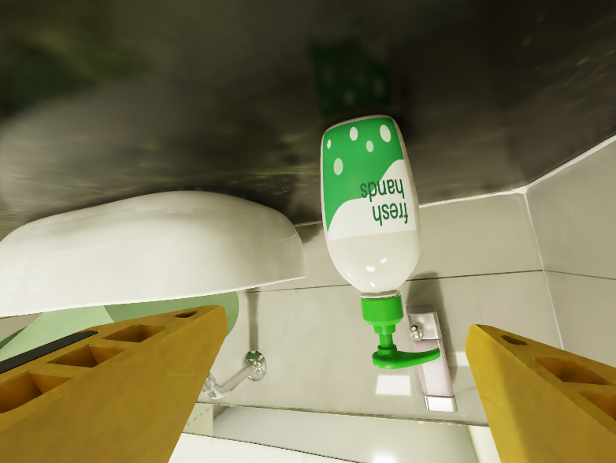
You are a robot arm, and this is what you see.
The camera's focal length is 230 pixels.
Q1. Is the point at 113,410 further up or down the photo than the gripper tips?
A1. down

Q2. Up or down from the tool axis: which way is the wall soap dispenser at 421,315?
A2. down

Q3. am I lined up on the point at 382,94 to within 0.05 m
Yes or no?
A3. no

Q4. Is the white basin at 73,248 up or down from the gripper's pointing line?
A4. down

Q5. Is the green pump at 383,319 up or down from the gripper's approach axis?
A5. down

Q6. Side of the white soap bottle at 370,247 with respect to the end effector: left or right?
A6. right

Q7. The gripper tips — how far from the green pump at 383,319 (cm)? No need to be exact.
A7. 7 cm

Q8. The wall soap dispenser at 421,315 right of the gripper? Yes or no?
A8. yes

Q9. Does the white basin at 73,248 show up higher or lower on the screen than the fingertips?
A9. higher

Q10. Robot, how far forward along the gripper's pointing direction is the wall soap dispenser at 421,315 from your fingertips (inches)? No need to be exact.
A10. 11 in

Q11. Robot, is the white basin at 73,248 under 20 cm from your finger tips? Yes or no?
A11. no

